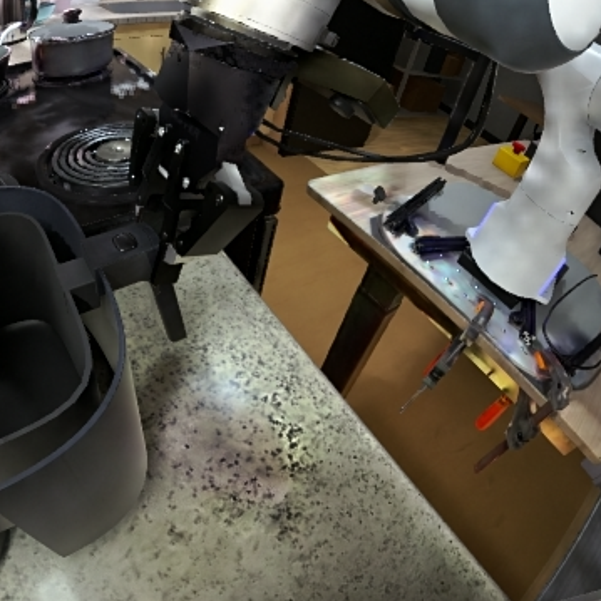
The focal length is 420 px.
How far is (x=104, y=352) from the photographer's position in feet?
1.206

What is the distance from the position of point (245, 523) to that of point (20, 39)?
1602mm

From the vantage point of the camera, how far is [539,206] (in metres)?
0.521

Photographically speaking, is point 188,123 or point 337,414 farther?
point 337,414

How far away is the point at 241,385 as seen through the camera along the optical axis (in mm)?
388

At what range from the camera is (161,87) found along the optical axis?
21.6cm

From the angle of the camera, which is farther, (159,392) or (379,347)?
(379,347)

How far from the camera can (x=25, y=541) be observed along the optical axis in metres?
0.238

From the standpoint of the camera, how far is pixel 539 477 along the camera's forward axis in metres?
1.365

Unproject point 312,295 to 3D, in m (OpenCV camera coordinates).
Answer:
(0.049, -0.021, 1.747)

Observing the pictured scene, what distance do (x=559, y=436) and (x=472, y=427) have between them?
1.007 metres

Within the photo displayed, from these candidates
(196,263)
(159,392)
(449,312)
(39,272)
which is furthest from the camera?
(449,312)

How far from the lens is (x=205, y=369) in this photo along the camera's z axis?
1.282 feet

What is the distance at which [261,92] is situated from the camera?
0.212 metres

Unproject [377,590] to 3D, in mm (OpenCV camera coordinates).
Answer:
(65, 234, 281)

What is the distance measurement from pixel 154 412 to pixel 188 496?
0.270 feet

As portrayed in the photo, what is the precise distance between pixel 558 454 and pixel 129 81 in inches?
76.44
